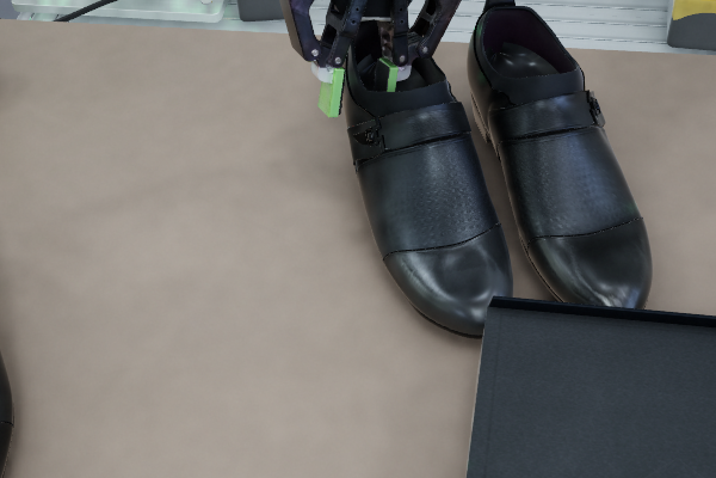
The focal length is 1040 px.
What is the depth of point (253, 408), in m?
0.686
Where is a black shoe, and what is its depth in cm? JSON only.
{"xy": [554, 183], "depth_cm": 71.9}
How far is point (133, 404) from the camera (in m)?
0.695
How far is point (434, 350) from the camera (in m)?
0.706
